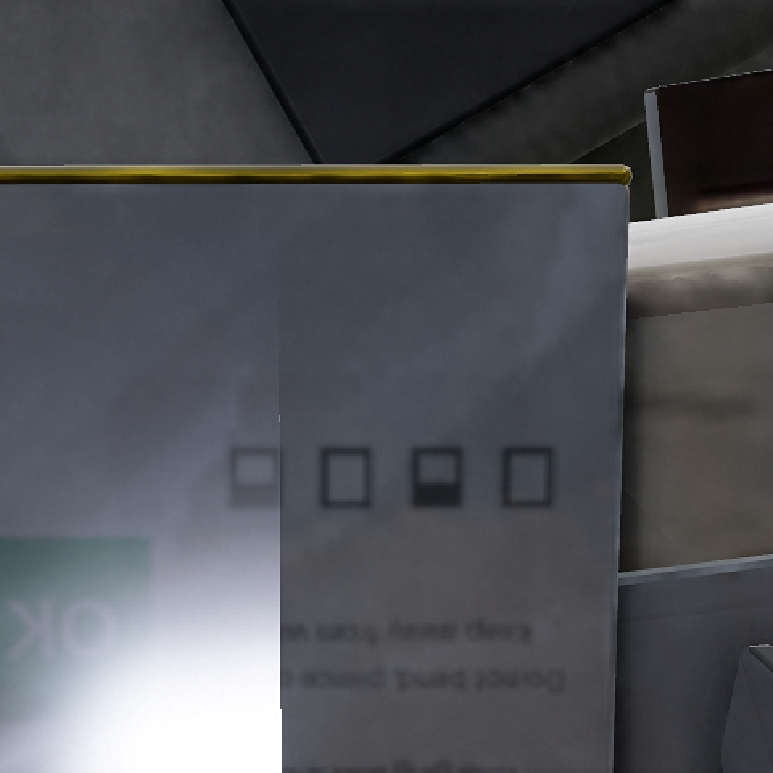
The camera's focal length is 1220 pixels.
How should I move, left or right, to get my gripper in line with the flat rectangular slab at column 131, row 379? Left.
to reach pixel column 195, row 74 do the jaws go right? No.
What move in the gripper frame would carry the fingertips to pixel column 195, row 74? 3.9 centimeters to the left / 3.3 centimeters down / 38.9 centimeters forward.
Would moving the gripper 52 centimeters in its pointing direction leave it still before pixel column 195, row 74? No.
